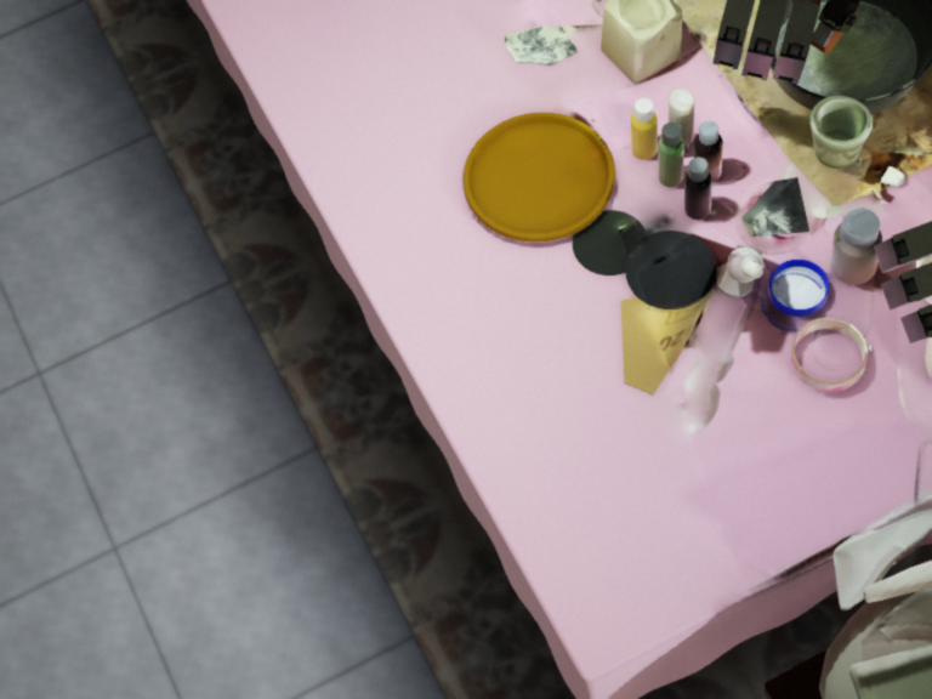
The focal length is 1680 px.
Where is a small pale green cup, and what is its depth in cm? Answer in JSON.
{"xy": [830, 115], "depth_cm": 213.8}
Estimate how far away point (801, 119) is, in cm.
219.3
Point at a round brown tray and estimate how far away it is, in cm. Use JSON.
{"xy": [520, 188], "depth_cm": 218.1}
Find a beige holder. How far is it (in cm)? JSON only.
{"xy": [636, 37], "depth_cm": 216.5}
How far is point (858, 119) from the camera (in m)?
2.122
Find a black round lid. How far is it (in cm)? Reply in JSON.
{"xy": [665, 282], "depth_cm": 209.8}
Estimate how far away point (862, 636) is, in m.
1.979
